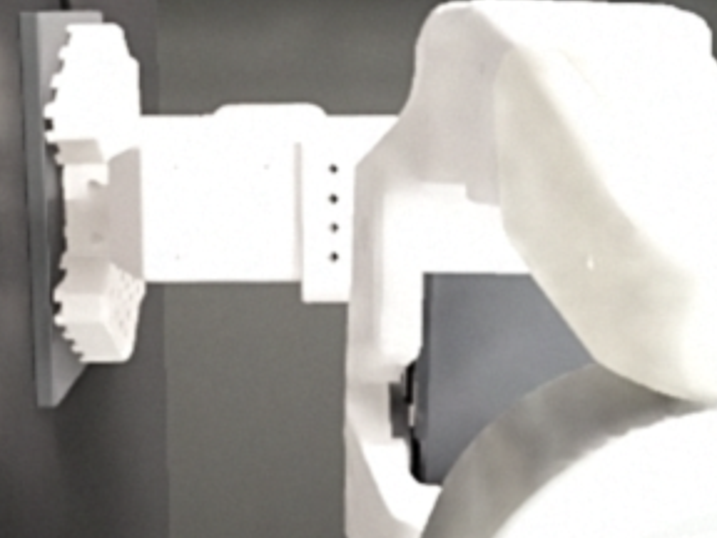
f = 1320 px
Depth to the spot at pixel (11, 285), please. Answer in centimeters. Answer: 37.4 cm
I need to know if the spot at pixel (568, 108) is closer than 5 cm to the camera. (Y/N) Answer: N
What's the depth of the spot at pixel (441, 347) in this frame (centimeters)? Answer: 15.0 cm
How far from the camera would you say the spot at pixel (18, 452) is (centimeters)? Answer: 38.3 cm
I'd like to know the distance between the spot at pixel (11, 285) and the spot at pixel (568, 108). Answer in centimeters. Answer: 29.4 cm
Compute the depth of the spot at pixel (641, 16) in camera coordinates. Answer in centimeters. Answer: 13.4 cm
